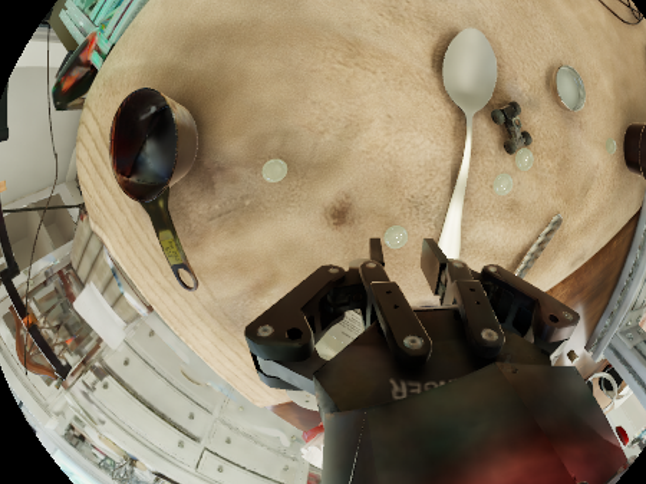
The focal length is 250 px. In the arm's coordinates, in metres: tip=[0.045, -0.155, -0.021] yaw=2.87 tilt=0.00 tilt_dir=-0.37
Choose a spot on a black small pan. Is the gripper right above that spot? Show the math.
Black small pan: at (170, 132)
Going straight down, the gripper lands at: (395, 239)
Offset right in the image ≈ -0.190 m
Offset up in the image ≈ 0.090 m
Image right, in the arm's axes = (cos(yaw), sin(yaw)) = (cos(2.87), sin(2.87)) = (-0.963, 0.268)
Image up, in the arm's axes = (-sin(yaw), cos(yaw)) = (-0.268, -0.963)
Move = offset right × image right + offset up × image up = -0.190 × (-0.963, 0.268) + 0.090 × (-0.268, -0.963) = (0.159, -0.138) m
Goal = tip + move = (0.045, -0.155) + (0.159, -0.138) = (0.204, -0.293) m
Distance to move = √(0.159² + (-0.138)²) = 0.211 m
Lined up (within 0.02 m)? 0.211 ≥ 0.02, so no
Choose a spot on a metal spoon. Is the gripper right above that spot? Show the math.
Metal spoon: at (465, 53)
Going straight down, the gripper lands at: (395, 239)
Offset right in the image ≈ 0.048 m
Offset up in the image ≈ 0.144 m
Image right, in the arm's axes = (cos(yaw), sin(yaw)) = (cos(2.87), sin(2.87)) = (-0.963, 0.268)
Image up, in the arm's axes = (-sin(yaw), cos(yaw)) = (-0.268, -0.963)
Move = offset right × image right + offset up × image up = 0.048 × (-0.963, 0.268) + 0.144 × (-0.268, -0.963) = (-0.085, -0.126) m
Goal = tip + move = (0.045, -0.155) + (-0.085, -0.126) = (-0.040, -0.281) m
Distance to move = √((-0.085)² + (-0.126)²) = 0.152 m
Lined up (within 0.02 m)? 0.152 ≥ 0.02, so no
